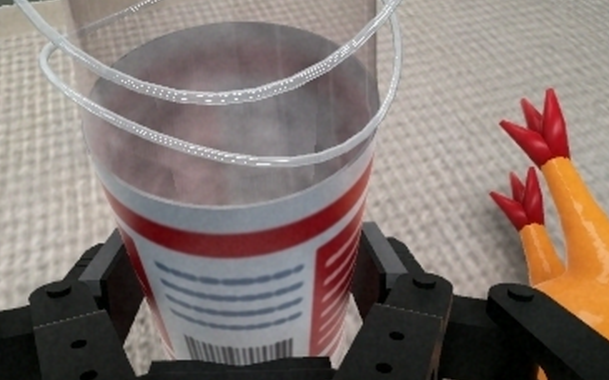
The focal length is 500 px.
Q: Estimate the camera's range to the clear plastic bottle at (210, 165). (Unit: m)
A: 0.079 m
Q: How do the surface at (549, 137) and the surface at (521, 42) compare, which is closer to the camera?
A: The surface at (549, 137)
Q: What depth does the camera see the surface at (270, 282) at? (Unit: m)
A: 0.103 m
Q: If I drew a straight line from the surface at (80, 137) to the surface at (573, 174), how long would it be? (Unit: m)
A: 0.271 m
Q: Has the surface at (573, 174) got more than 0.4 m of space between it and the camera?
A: No
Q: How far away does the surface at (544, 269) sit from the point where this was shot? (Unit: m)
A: 0.228 m
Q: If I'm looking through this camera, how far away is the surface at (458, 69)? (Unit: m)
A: 0.369 m
